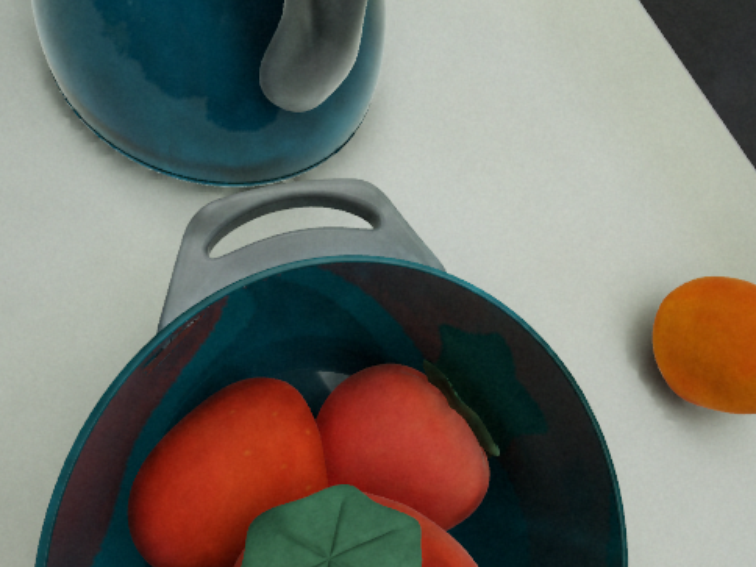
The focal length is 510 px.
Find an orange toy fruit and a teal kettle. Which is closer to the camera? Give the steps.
Orange toy fruit: at (695, 341), depth ≈ 19.7 cm
Teal kettle: at (246, 53), depth ≈ 14.8 cm
Depths: 14.8 < 19.7
Answer: teal kettle
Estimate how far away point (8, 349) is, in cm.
16.2
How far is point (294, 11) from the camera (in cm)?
12.6
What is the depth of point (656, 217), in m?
0.249
